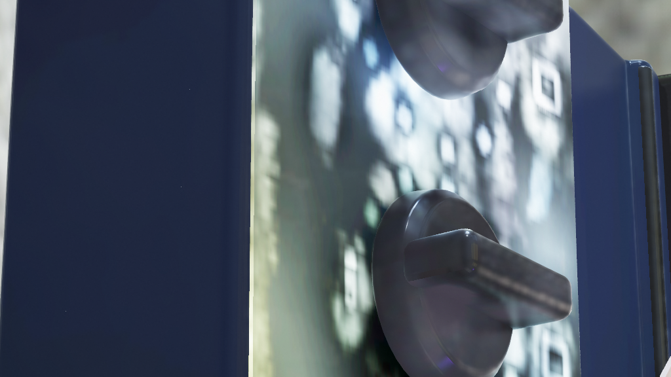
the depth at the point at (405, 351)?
approx. 49.9 cm
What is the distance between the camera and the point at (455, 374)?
approx. 50.4 cm
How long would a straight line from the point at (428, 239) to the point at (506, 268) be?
approx. 1.9 cm
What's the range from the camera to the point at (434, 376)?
approx. 50.3 cm
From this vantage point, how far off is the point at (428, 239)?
approx. 49.5 cm
